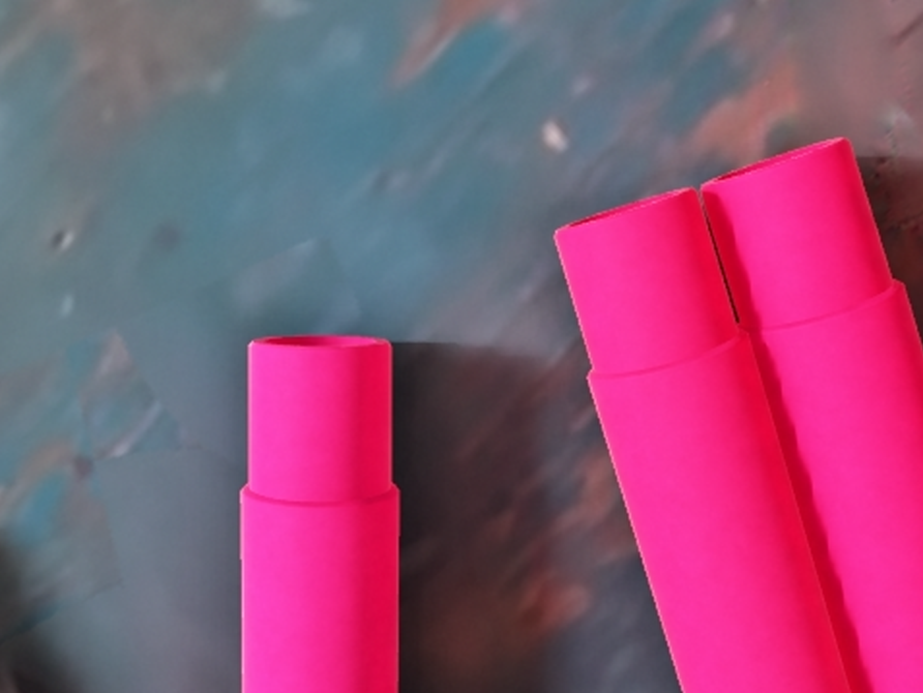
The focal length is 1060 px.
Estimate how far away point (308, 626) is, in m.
0.16
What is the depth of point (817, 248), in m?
0.16
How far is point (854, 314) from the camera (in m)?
0.16
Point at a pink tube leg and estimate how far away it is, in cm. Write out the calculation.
Pixel: (300, 676)
Edge pixels: (242, 660), (398, 660)
Apparent size = 398 − 242 = 156 px
True size ≈ 2.5 cm
Distance from the camera = focal length × true size ÷ apparent size = 1060 × 2.5 ÷ 156 = 17.0 cm
